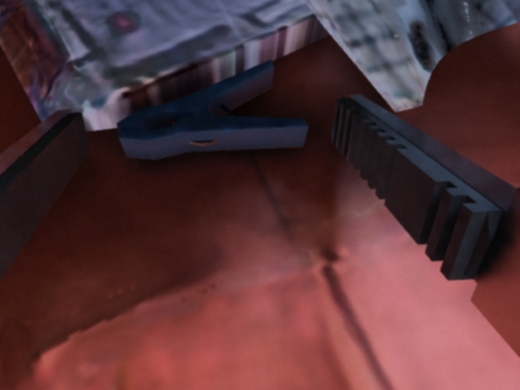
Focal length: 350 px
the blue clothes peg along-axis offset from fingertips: 1.0 centimetres.
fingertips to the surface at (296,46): 5.6 centimetres.
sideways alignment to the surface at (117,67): Left by 2.9 centimetres.
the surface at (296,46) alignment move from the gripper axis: Right by 3.3 centimetres; up by 1.4 centimetres.
